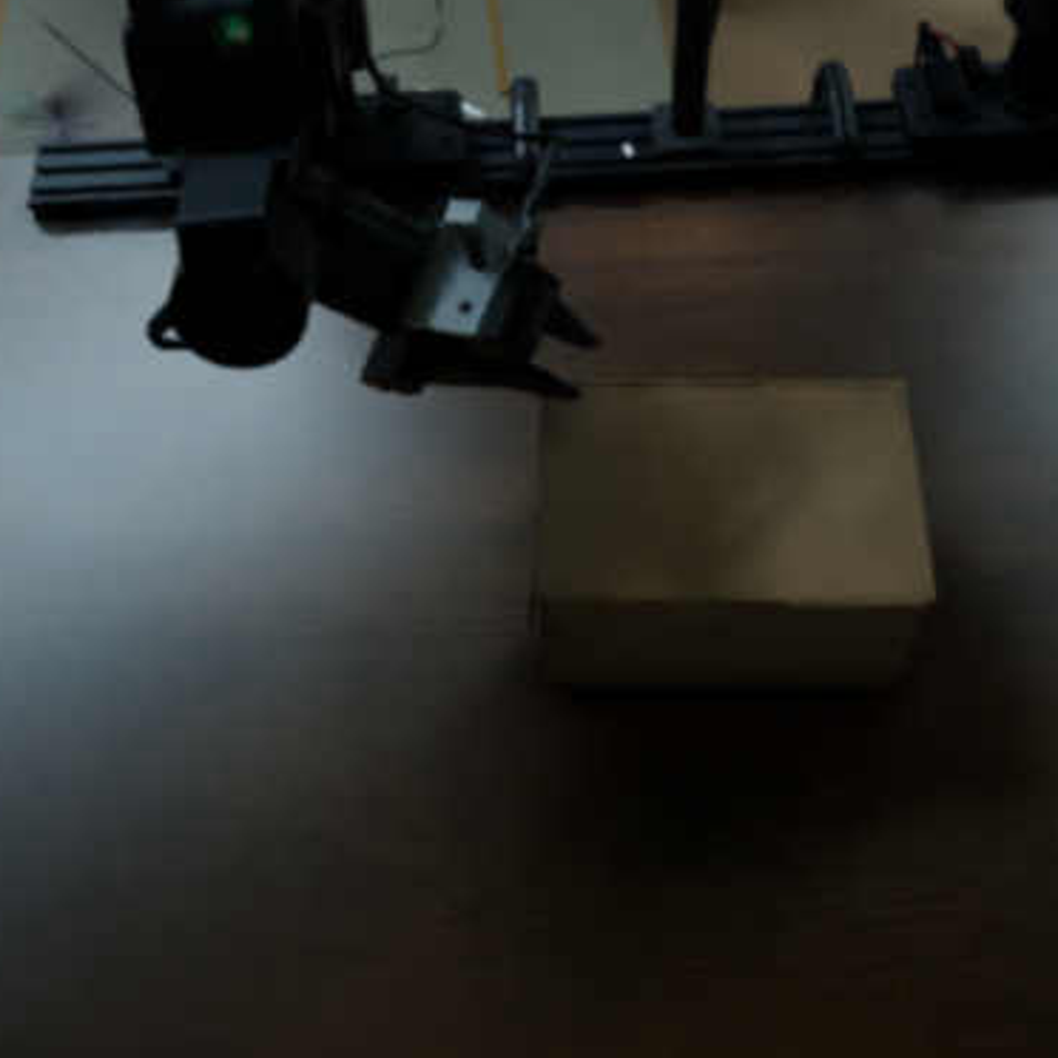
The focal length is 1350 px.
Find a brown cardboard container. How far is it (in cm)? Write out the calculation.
Pixel: (678, 507)
Endpoints: (535, 533), (927, 533)
Size in pixels = 927 - 535 = 392 px
Actual size ≈ 19.5 cm
Distance = focal length * actual size / size in pixels = 1350 * 19.5 / 392 = 67.2 cm
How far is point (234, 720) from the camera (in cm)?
73.6
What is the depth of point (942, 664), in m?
0.750
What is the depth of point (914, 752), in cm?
72.3
